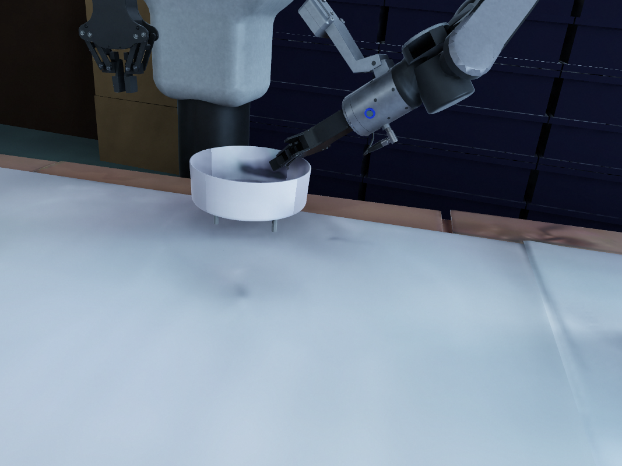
How far is the point at (276, 297) from me, looking through this camera in cm?
53.8cm

Q: distance between the point at (347, 243) and the point at (359, 17) in cm?
135.1cm

Which is nearer to the camera, would you say: the point at (51, 418) or the point at (465, 44)?
the point at (51, 418)

What's the as-the-crow-flies distance from the point at (276, 297) to the point at (259, 454) in cm?
20.3cm

What depth would a depth sensor at the camera report for the point at (347, 243) in cm?
67.3cm

camera to the point at (259, 454) distance pls
Report lengths in cm.
35.3cm

